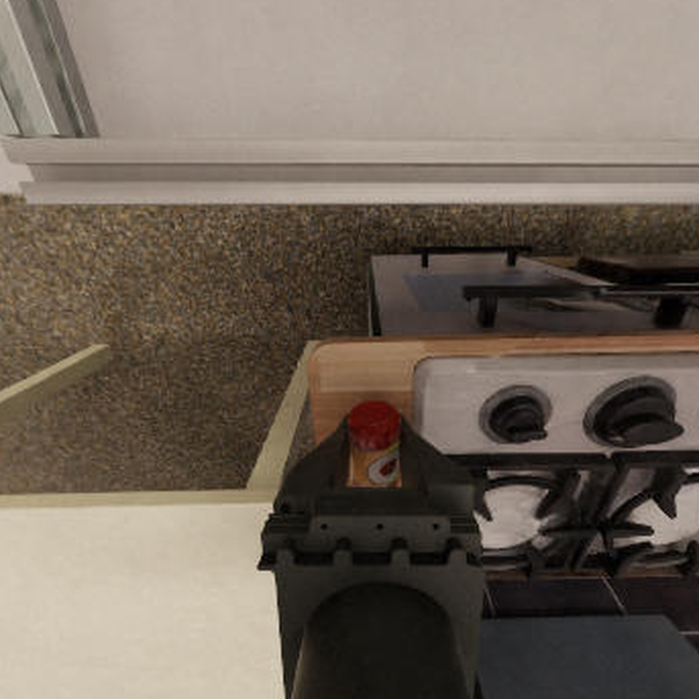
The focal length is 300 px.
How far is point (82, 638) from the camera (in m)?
0.436
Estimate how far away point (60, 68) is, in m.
0.099
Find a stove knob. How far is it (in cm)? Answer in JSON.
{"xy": [642, 410], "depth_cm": 19.4}
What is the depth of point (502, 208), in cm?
63.8
